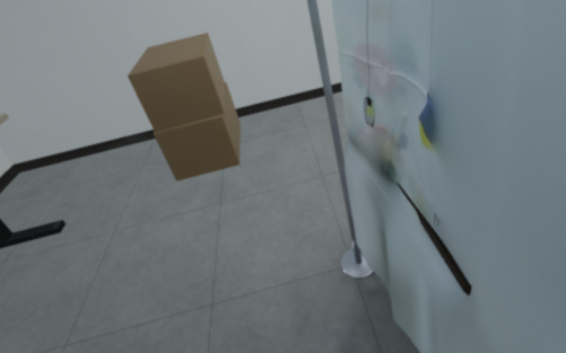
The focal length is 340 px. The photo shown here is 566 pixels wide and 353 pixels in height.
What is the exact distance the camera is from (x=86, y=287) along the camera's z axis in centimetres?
179.1

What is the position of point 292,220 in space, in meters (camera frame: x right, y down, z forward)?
(0.054, 0.207, 1.778)

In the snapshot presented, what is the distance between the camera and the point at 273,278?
1.559 m

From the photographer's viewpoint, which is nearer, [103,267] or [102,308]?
[102,308]

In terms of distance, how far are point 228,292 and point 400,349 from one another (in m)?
0.707

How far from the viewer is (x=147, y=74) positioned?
5.974ft

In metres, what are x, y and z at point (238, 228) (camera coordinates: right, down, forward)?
(-0.216, 0.247, 1.829)

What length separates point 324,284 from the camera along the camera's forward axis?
4.831 ft

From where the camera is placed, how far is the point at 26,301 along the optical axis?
1817 mm

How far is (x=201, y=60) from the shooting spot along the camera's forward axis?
181.2cm

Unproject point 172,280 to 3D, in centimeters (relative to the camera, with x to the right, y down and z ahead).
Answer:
(-49.1, 44.8, 169.0)

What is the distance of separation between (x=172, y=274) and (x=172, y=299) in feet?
0.428

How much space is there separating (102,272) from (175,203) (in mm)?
477

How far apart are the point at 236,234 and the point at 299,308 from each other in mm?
528

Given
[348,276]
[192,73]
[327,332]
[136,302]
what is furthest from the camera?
[192,73]

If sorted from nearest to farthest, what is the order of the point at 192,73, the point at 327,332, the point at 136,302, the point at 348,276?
the point at 327,332 < the point at 348,276 < the point at 136,302 < the point at 192,73

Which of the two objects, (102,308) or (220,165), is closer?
(102,308)

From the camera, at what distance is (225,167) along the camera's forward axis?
7.384ft

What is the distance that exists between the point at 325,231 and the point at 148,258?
0.888m

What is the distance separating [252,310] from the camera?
4.837 feet

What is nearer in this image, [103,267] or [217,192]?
[103,267]

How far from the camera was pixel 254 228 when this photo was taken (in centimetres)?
180.1

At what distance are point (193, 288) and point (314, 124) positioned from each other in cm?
131.7
